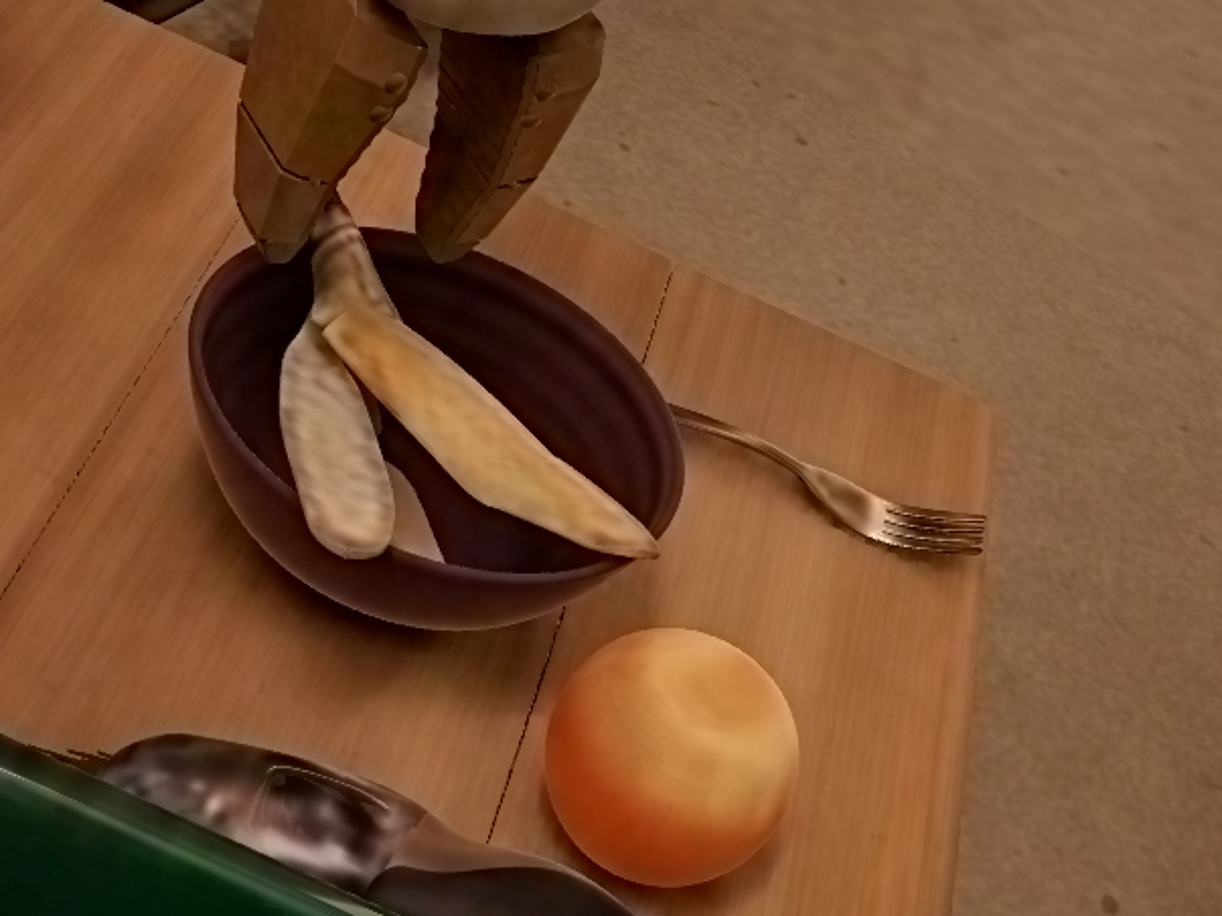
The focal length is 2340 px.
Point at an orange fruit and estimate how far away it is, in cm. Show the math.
Location: (655, 791)
Opposite edges: (671, 628), (671, 887)
Size in the image = 887 − 628 = 259 px
Actual size ≈ 7.3 cm
Distance from the camera = focal length × actual size / size in the image = 2340 × 7.3 / 259 = 66.0 cm
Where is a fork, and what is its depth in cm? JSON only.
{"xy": [912, 525], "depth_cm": 84.5}
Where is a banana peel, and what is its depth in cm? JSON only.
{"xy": [329, 473], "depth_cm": 65.2}
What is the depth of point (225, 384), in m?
0.714
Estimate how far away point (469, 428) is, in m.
0.692
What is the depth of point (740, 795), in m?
0.641
